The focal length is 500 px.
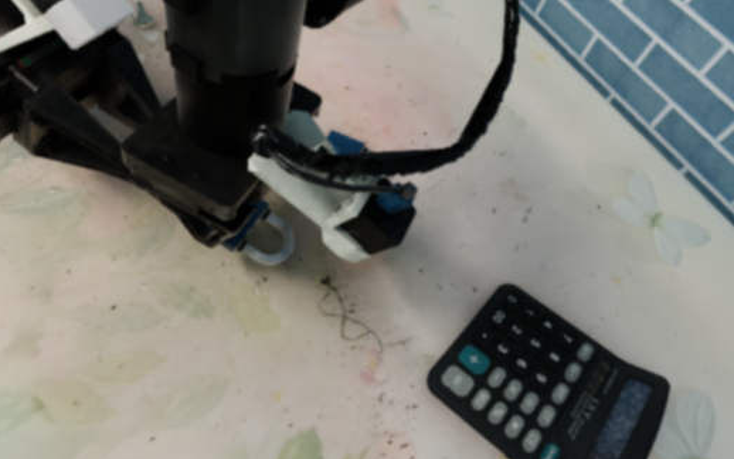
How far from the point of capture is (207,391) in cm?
34.0

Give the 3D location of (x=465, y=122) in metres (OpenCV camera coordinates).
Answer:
(0.106, -0.115, 0.530)

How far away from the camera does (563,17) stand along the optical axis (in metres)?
0.63

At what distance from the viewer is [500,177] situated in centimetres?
49.7

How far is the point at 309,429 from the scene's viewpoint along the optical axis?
1.111 feet

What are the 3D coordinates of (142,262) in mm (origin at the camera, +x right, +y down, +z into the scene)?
(-165, 25, 379)

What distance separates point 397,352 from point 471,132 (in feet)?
0.59

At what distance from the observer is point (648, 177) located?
1.777 feet

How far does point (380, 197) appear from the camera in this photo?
0.895ft

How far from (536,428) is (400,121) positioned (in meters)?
0.31

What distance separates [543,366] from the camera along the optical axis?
0.37 metres

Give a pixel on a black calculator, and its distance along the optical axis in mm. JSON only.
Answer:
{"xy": [571, 411], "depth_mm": 352}

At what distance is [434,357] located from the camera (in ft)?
1.25

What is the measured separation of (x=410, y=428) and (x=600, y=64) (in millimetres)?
503

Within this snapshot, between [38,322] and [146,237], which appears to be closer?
[38,322]

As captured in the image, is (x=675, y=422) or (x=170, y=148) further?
(x=675, y=422)

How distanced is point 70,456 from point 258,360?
119 mm

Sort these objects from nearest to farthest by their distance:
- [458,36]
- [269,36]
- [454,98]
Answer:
[269,36] < [454,98] < [458,36]
